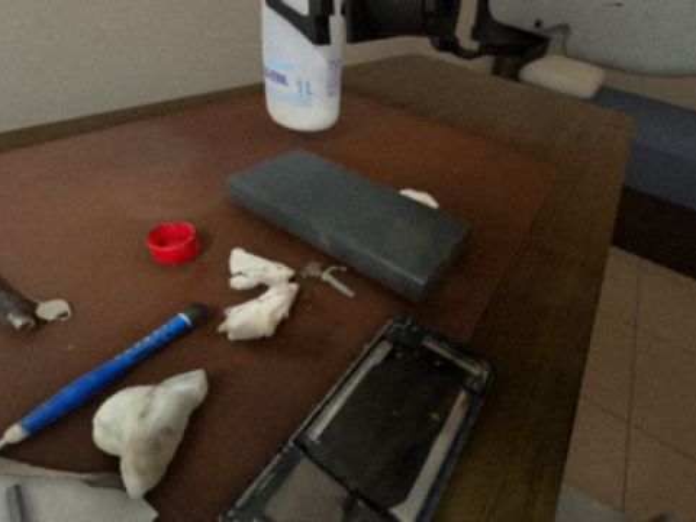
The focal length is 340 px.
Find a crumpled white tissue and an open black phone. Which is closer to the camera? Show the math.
Crumpled white tissue: pixel (132, 416), depth ≈ 15.3 cm
Open black phone: pixel (429, 387), depth ≈ 19.7 cm
Depths: 15.3 < 19.7
Closer: crumpled white tissue
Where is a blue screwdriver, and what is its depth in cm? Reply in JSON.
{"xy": [58, 408], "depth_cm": 16.2}
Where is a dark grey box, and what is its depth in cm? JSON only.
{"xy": [302, 206], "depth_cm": 28.1}
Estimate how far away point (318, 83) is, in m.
0.367
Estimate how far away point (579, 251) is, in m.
0.342
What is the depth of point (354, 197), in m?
0.302
